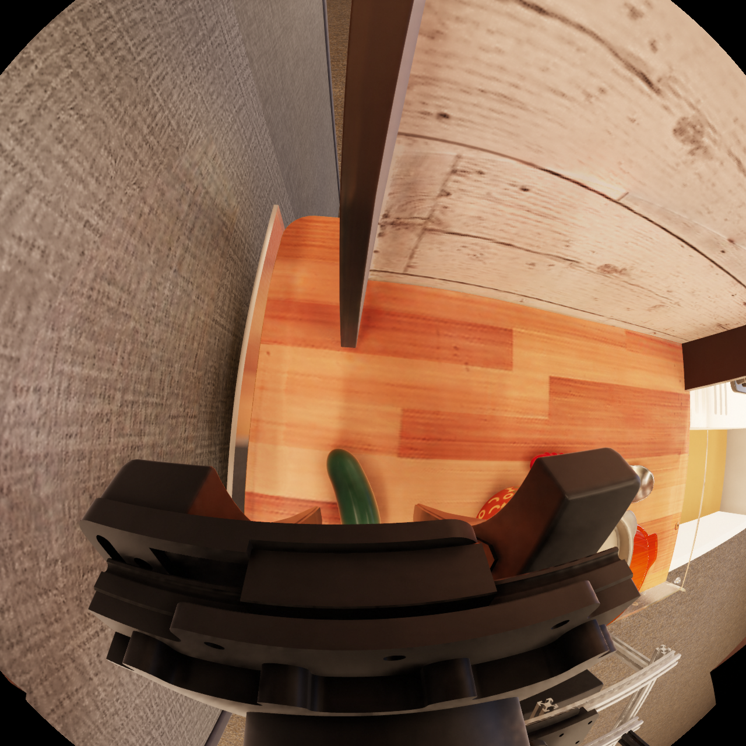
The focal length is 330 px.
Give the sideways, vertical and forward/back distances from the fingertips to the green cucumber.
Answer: I can touch the green cucumber with my fingertips by moving 0.4 in left, 0.4 in up and 0.9 in forward.
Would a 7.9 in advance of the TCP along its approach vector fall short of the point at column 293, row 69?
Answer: yep
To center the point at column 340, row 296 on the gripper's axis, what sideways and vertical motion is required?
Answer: In the plane at right angles to the fingers, the tool must move to align with the point at column 340, row 296 by 0.4 in left and 3.9 in up.
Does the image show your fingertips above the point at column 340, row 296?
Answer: Nope.
